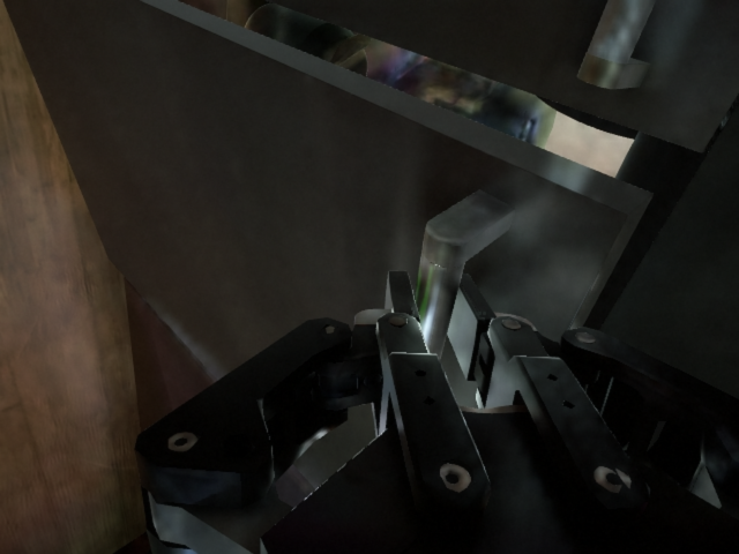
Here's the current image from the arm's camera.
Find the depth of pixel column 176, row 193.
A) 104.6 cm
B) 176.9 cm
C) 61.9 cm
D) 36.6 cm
D)
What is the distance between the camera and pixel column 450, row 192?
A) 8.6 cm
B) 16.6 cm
B)
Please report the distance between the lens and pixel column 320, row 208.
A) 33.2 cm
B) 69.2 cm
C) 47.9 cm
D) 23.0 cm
D)
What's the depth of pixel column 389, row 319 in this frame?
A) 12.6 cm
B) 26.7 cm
A)
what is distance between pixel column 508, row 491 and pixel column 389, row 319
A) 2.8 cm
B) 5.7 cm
B)
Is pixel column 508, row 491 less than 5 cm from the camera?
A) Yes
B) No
B)
